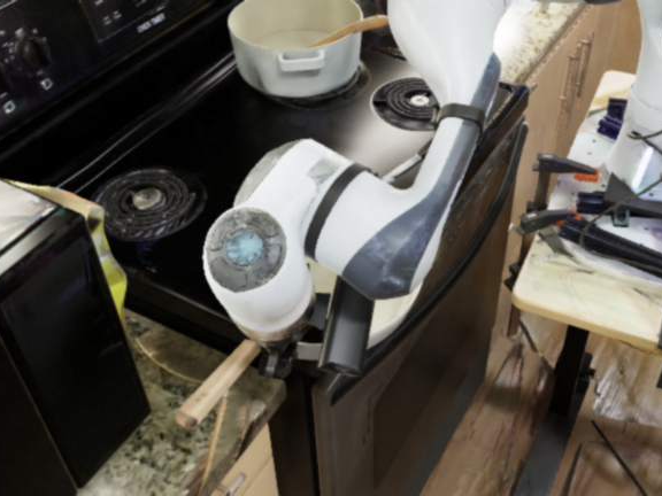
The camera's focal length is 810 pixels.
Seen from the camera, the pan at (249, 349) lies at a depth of 0.99 m.
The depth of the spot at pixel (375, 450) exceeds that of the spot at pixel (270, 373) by 0.46 m.
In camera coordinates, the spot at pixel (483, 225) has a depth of 1.32 m.
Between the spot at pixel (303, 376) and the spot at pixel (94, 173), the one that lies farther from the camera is the spot at pixel (94, 173).
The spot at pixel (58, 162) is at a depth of 1.34 m.
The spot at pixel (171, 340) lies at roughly 1.15 m from the camera.
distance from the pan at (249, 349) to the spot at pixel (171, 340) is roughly 0.21 m
